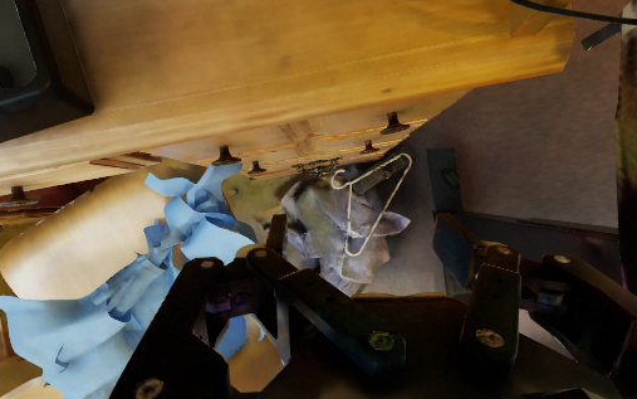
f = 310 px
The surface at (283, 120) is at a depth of 244 millimeters.
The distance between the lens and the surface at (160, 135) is 240 millimeters.
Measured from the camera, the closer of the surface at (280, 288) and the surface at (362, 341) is the surface at (362, 341).
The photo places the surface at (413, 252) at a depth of 1009 millimeters.
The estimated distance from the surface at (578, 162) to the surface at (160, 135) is 1205 millimeters.
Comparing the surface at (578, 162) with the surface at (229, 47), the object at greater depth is the surface at (578, 162).
